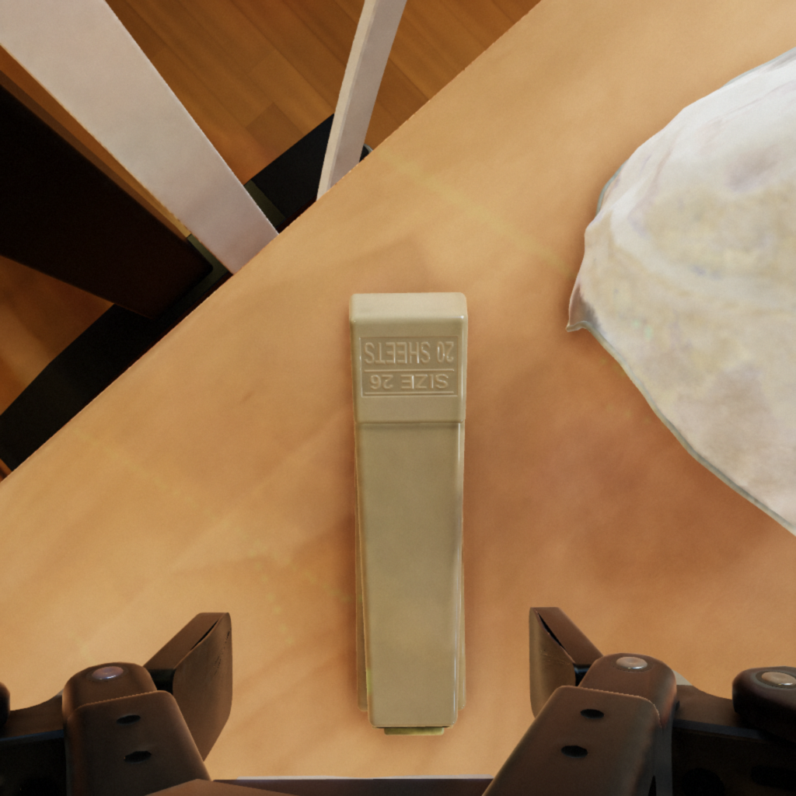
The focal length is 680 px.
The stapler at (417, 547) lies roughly 4.2 centimetres from the fingertips.
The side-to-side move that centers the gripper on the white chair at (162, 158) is 8.6 centimetres to the left.
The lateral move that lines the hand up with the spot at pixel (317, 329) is 2.4 centimetres to the left.
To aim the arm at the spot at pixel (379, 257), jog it 0.3 centimetres to the left and 10.9 centimetres up.
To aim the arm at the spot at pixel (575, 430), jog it 6.6 centimetres to the right and 4.8 centimetres up.
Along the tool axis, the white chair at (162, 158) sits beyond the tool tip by 10.3 centimetres.
